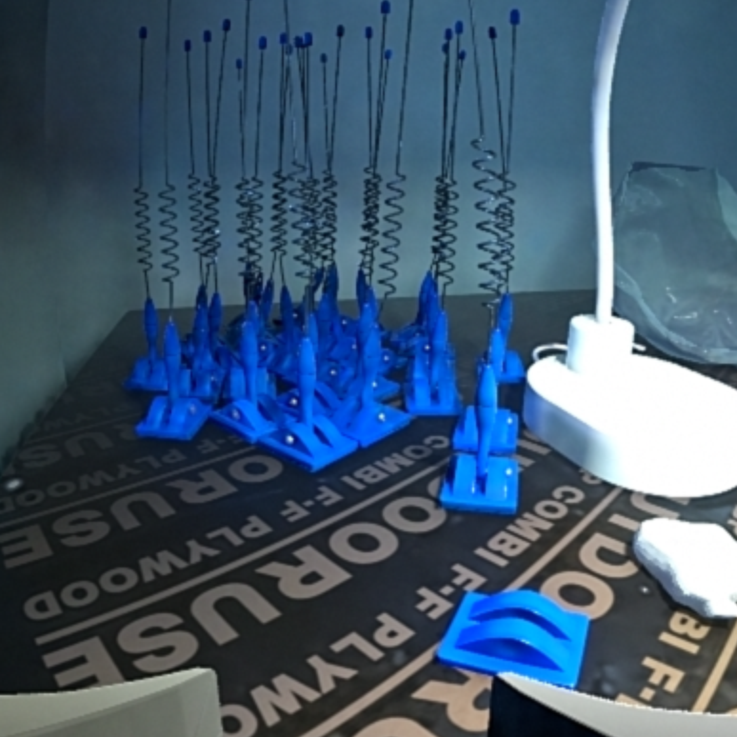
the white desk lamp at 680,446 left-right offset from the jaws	146 mm right.
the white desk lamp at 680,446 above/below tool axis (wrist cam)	14 mm up.
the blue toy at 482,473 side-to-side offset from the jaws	53 mm right.
